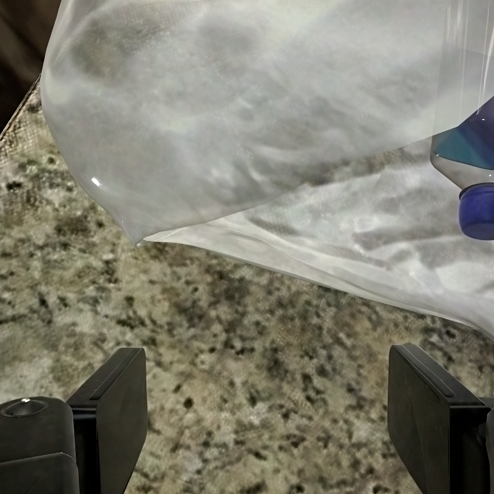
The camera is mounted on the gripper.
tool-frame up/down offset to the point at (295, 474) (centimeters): 10.3 down
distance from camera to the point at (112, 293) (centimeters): 27.6
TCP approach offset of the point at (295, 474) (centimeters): 14.6
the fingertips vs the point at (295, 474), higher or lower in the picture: higher
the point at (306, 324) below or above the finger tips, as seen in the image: above
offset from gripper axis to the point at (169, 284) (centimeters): 5.4 to the left, 0.2 up
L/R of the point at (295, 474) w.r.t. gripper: right
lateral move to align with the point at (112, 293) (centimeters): 8.6 to the left
